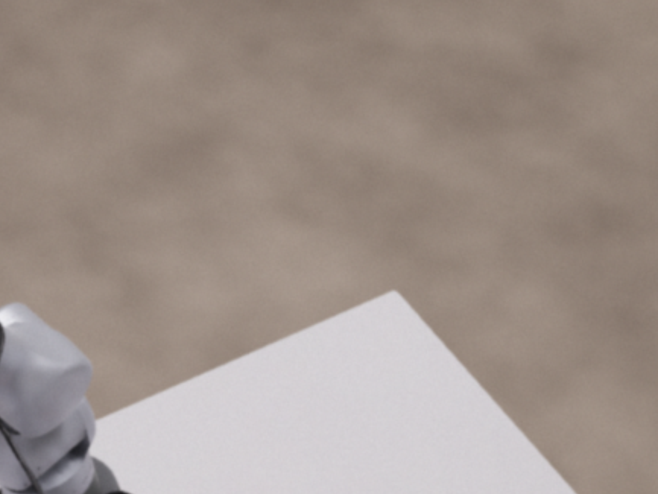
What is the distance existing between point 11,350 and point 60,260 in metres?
1.59

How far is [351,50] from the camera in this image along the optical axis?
17.764 ft

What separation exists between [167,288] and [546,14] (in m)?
0.56

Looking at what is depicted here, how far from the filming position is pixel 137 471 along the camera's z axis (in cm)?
403.8

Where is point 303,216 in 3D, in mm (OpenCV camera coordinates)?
(-25, -29, 5258)

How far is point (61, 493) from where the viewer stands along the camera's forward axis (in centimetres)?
372.4

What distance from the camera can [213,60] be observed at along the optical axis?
537.2cm

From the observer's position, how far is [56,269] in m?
5.16

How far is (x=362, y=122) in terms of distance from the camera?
5353mm

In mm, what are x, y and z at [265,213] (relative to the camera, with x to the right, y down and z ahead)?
(-61, -32, 5252)

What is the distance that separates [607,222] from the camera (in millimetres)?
5325

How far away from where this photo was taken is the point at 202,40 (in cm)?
538.7

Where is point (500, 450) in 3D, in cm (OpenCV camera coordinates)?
(12.8, 15.2, 411.5)

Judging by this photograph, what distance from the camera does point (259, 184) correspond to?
5.28 meters
